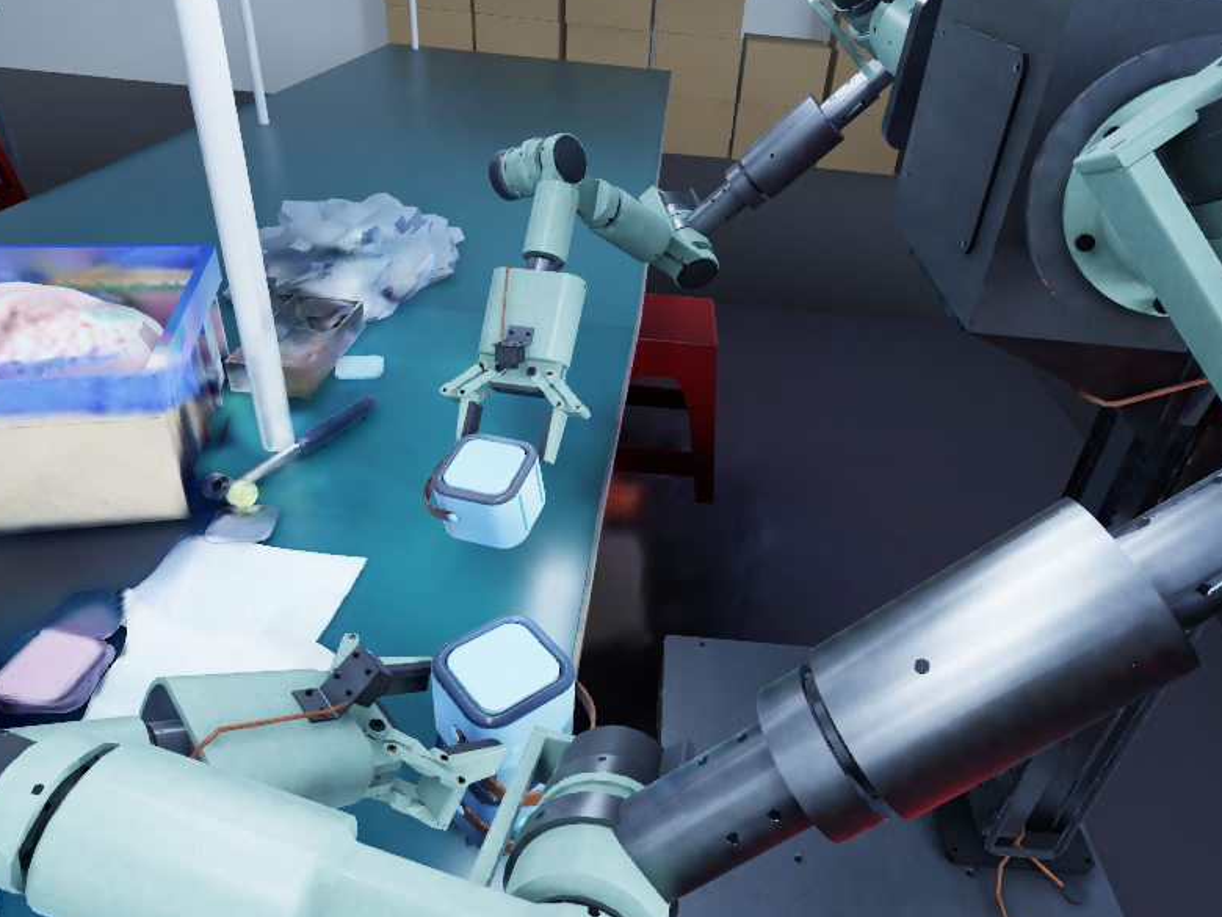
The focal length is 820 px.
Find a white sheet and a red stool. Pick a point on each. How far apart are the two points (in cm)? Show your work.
White sheet: at (289, 590), depth ≈ 81.7 cm
Red stool: at (674, 345), depth ≈ 203.7 cm
Offset across the image ≈ 55.1 cm
Depth offset = 203.7 − 81.7 = 122.0 cm
Total distance = √(offset across the image² + depth offset²) = √(55.1² + 122.0²) = 133.9 cm
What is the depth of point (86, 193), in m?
1.722
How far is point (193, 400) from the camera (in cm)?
97.4
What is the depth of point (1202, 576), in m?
0.285
